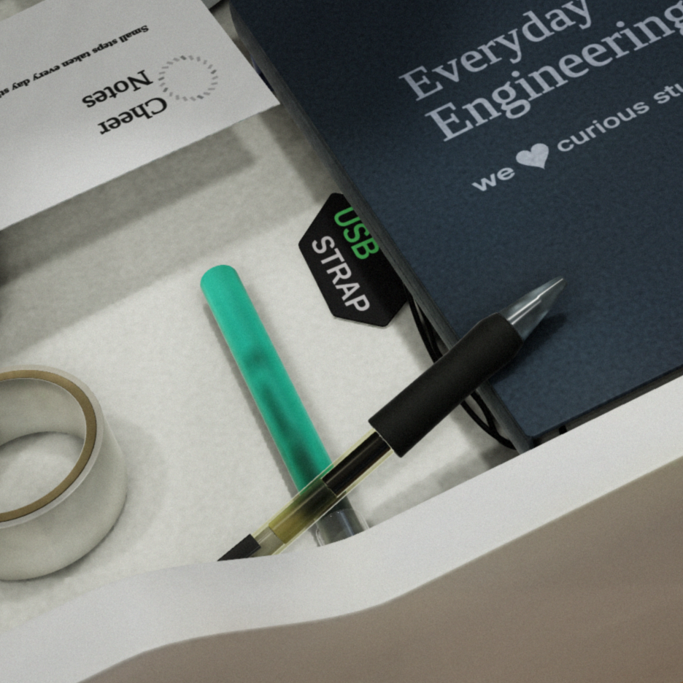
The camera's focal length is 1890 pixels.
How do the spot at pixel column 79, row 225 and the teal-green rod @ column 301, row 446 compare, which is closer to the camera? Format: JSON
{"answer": "teal-green rod @ column 301, row 446"}

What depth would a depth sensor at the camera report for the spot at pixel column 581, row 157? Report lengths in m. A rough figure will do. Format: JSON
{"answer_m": 0.46}

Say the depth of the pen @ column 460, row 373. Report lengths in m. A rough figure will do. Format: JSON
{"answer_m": 0.42}

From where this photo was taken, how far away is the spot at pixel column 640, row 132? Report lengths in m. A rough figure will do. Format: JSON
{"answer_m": 0.47}

